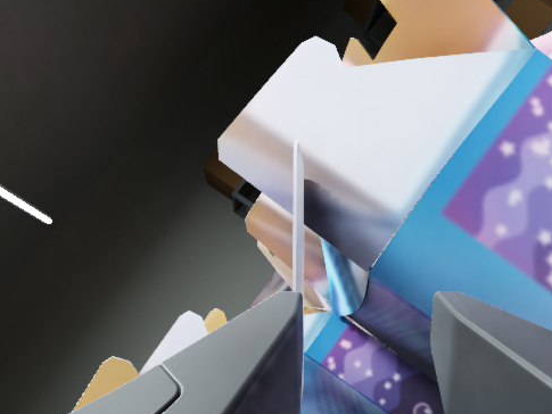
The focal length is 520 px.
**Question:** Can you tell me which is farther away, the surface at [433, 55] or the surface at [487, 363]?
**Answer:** The surface at [433, 55]

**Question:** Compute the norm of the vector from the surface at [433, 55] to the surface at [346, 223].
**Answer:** Approx. 10.0 centimeters

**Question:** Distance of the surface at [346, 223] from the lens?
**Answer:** Approx. 14.2 centimeters

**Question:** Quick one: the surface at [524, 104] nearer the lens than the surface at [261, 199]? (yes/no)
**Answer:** Yes

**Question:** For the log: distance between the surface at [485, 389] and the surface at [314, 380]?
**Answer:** Approx. 12.1 centimeters

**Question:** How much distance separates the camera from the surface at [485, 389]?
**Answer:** Approx. 5.9 centimeters

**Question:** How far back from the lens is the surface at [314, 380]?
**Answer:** Approx. 17.3 centimeters

